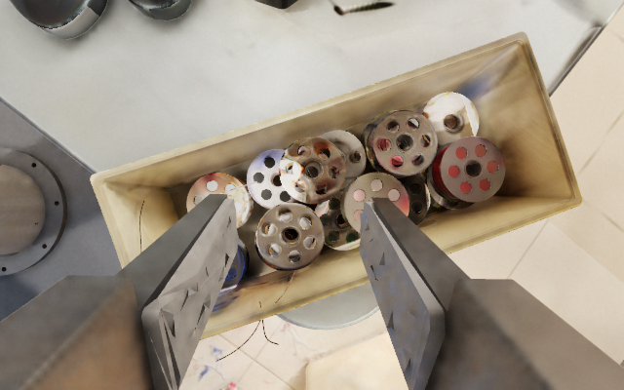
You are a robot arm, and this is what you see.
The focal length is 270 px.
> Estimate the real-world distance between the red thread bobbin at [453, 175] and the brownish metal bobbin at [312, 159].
They're about 5.7 cm apart.
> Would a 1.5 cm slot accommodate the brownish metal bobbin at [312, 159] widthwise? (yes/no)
no
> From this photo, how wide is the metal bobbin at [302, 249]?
My estimate is 2.6 cm.
